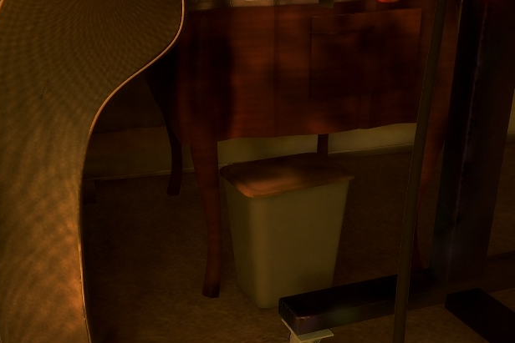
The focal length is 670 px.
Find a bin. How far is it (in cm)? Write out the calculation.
Pixel: (295, 234)
Opposite edges: (232, 243), (338, 244)
Apparent size = √((338 - 232)² + (244 - 243)²) = 106 px
Physical size ≈ 20.5 cm
Depth = focal length · physical size / apparent size = 670 · 20.5 / 106 = 129.6 cm
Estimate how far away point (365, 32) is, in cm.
116.3
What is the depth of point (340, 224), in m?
1.286
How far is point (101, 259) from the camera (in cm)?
152.4
